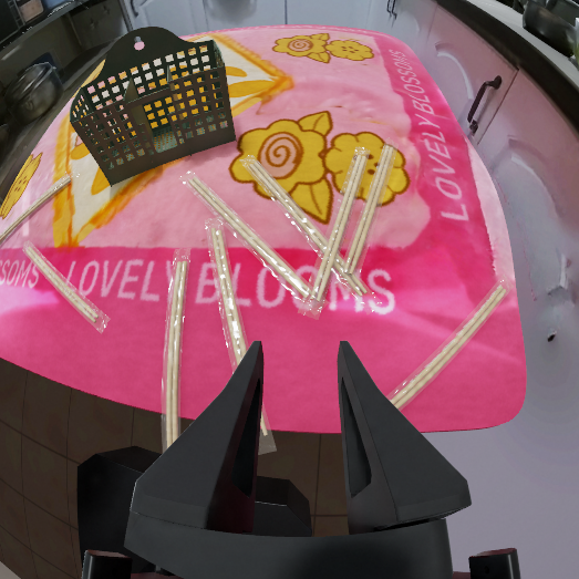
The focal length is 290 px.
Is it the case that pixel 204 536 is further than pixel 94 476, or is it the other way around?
pixel 94 476

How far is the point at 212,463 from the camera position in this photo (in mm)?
58

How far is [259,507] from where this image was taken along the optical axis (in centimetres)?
49.3

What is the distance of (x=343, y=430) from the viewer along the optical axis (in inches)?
4.06

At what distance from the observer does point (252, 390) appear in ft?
0.312

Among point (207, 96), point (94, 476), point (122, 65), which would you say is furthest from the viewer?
point (94, 476)

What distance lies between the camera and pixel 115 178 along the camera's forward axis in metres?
0.313

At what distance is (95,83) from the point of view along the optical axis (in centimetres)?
24.0

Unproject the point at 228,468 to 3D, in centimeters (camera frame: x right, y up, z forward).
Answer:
(-1.6, -4.5, 6.2)

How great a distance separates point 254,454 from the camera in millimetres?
97

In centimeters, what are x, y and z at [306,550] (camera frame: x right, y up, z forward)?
(0.3, -5.1, 4.0)

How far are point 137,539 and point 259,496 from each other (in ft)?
2.102

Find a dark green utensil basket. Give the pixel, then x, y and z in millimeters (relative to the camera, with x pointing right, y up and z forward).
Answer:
(163, 41), at (-155, 297, 233)

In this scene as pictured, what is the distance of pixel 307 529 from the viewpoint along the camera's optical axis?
47.0cm

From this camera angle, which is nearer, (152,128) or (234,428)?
(234,428)

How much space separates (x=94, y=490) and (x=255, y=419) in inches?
30.31

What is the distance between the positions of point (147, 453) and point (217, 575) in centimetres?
86.7
